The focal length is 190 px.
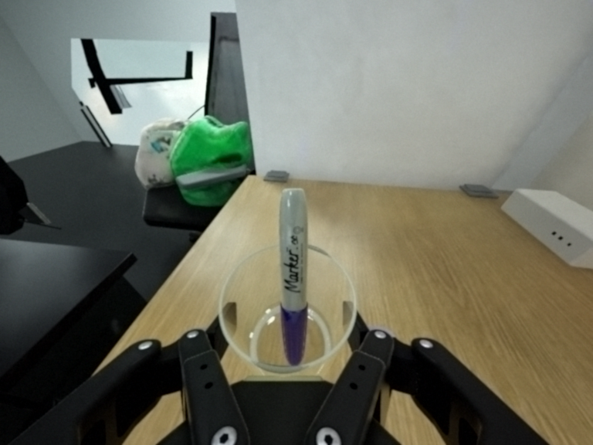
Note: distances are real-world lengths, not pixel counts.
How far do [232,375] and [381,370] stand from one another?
0.200m

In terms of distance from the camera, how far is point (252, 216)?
42.2 cm

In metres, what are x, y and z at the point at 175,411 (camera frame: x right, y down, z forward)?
(-0.115, 0.180, 0.181)

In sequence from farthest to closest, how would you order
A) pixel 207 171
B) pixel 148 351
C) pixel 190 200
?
pixel 190 200 → pixel 207 171 → pixel 148 351

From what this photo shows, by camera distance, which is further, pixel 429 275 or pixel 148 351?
pixel 429 275

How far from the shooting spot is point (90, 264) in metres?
0.327

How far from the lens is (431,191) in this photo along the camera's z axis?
1.705ft

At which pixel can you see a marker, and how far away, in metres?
(292, 209), 0.123 metres

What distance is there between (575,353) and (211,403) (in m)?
0.403

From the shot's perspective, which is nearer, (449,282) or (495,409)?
(495,409)

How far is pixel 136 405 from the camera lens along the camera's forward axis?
0.268ft

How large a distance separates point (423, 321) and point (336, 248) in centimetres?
16.0

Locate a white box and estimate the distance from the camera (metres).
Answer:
[560, 232], 0.338 metres

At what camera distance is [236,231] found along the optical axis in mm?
383

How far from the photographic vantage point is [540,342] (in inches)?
9.11

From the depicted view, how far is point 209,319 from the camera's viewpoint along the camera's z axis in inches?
9.76

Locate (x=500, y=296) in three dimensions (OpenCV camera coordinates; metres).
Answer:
(0.300, 0.108, 0.279)

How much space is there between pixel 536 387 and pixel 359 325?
262 mm

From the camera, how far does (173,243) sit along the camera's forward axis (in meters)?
1.385
